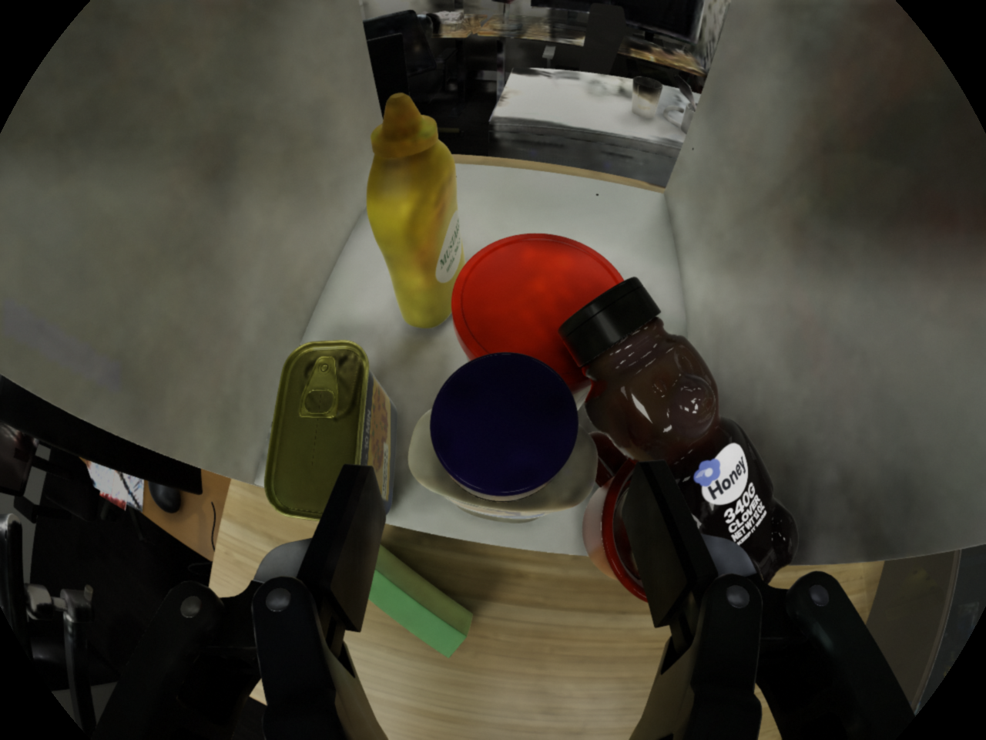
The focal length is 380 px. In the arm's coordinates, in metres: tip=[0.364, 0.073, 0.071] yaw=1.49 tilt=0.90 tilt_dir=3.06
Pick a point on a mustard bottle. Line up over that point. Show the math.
Mustard bottle: pixel (394, 203)
Where the gripper would land: (504, 480)
Gap right in the image ~ -0.058 m
Gap up in the image ~ 0.149 m
Image right, in the arm's axes = (cos(yaw), sin(yaw)) = (cos(1.49), sin(1.49)) = (0.081, 0.997)
Image up, in the arm's axes = (-sin(yaw), cos(yaw)) = (-0.997, 0.081)
Move = gap right * image right + gap up * image up = -0.058 * (0.081, 0.997) + 0.149 * (-0.997, 0.081) = (-0.153, -0.046) m
Goal = tip + move = (0.364, 0.073) + (-0.153, -0.046) = (0.211, 0.027) m
Length of the move = sqrt((-0.153)**2 + (-0.046)**2) = 0.160 m
Lined up before the move (within 0.02 m)? 0.160 >= 0.02, so no
